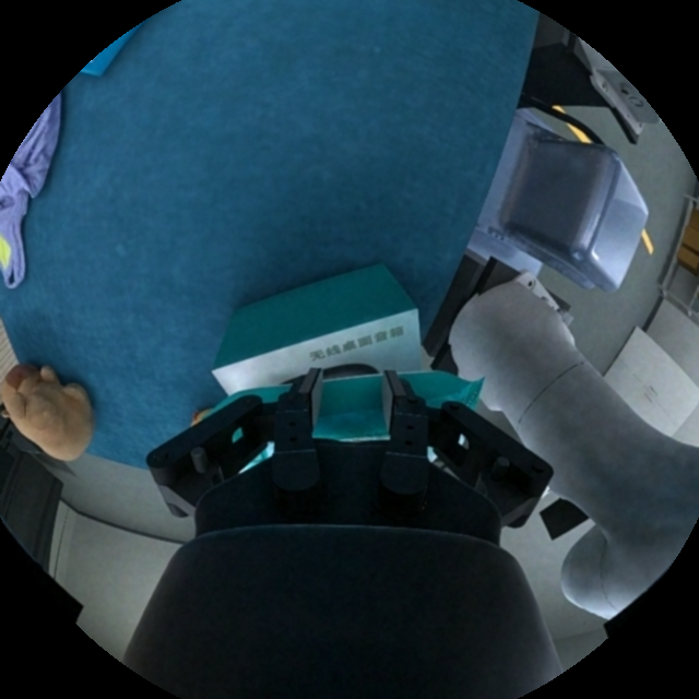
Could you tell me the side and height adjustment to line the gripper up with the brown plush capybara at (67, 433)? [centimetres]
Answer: left 41.3 cm; down 11.3 cm
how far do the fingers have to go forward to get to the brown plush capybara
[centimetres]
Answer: approximately 2.3 cm
